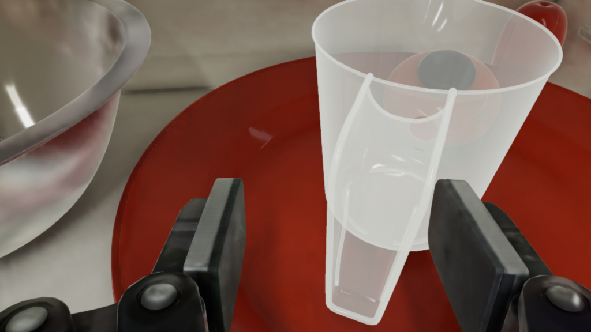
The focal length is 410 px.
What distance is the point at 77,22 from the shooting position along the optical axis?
22.3 centimetres

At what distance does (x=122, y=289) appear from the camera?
0.452ft

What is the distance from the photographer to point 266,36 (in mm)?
277

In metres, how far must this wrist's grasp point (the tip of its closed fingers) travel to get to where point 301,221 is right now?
0.080

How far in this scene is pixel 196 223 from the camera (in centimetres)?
9.2

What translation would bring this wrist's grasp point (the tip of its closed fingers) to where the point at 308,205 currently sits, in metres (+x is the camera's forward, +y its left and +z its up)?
(0.086, 0.005, -0.008)

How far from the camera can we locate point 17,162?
12.9 cm

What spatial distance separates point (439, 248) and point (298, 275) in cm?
7.9

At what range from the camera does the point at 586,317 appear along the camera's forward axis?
0.062m

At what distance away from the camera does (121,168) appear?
0.757 feet

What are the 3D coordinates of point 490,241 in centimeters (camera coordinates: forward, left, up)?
(7.9, -3.7, -1.5)

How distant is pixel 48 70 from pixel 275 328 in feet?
0.652

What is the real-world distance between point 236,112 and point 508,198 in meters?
0.147

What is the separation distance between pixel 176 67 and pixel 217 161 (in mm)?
114

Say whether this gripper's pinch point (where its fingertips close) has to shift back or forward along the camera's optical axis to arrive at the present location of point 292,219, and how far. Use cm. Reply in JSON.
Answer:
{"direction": "forward", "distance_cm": 7.9}

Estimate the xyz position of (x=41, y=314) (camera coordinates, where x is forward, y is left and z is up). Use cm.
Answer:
(6.1, 3.8, -2.2)

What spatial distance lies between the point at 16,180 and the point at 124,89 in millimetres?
172

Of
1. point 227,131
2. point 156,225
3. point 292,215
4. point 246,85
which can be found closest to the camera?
point 156,225

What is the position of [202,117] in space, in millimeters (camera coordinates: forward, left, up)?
(220, 49, 26)

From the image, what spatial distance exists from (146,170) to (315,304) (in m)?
0.094

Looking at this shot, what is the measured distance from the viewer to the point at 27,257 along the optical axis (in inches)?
7.25

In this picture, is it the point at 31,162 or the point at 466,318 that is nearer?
the point at 466,318

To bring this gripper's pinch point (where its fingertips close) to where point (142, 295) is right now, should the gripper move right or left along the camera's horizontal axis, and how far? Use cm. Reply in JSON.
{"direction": "left", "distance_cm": 3.5}

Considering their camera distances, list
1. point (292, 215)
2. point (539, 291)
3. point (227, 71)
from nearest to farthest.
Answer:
point (539, 291) < point (292, 215) < point (227, 71)

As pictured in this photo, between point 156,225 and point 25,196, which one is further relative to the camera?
point 156,225

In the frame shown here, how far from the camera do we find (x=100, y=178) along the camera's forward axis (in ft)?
0.734
